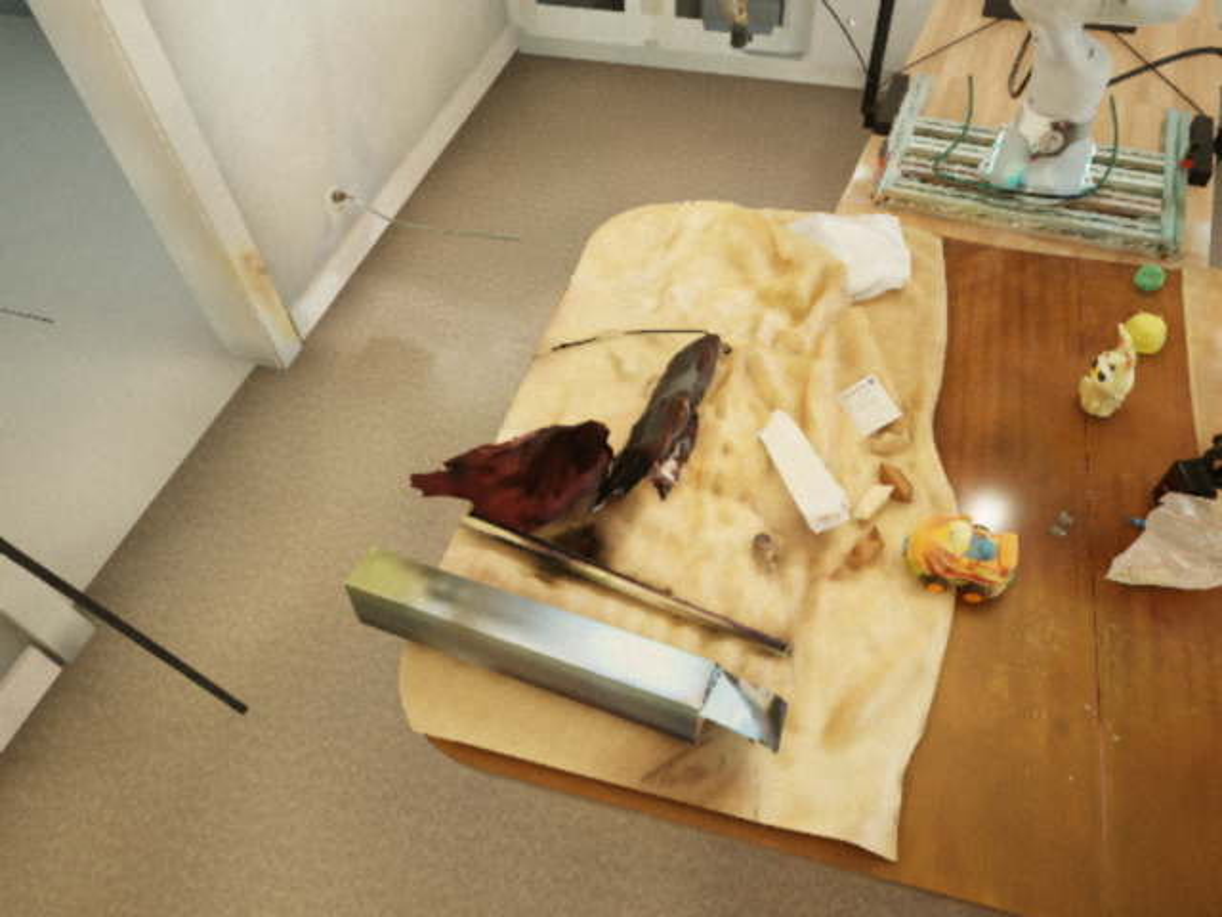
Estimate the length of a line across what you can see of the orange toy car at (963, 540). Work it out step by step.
True size ≈ 8.0 cm
Endpoints: (952, 582), (970, 517)
Size in the image = √((970 - 952)² + (582 - 517)²) = 67 px
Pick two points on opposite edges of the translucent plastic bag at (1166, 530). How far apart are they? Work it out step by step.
True size ≈ 11.0 cm
Endpoints: (1162, 586), (1169, 493)
Size in the image = √((1169 - 1162)² + (586 - 493)²) = 93 px
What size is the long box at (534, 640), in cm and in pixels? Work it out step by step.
True size ≈ 51.1 cm
Endpoints: (351, 574), (782, 731)
Size in the image = √((782 - 351)² + (731 - 574)²) = 459 px
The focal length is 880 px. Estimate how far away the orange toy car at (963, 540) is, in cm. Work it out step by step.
Depth = focal length × true size / size in the image = 880 × 8.0 / 67 = 105.1 cm
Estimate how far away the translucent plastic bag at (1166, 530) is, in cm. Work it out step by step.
Depth = focal length × true size / size in the image = 880 × 11.0 / 93 = 104.1 cm
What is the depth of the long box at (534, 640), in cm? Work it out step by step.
Depth = focal length × true size / size in the image = 880 × 51.1 / 459 = 98.0 cm
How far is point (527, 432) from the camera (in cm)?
119.2
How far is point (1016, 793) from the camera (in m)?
0.91
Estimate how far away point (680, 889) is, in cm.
155.0
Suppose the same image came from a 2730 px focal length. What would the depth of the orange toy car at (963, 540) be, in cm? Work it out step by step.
Depth = focal length × true size / size in the image = 2730 × 8.0 / 67 = 326.0 cm
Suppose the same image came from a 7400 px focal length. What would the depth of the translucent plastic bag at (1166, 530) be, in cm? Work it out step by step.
Depth = focal length × true size / size in the image = 7400 × 11.0 / 93 = 875.3 cm
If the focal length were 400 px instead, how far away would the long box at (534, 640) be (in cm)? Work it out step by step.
Depth = focal length × true size / size in the image = 400 × 51.1 / 459 = 44.5 cm
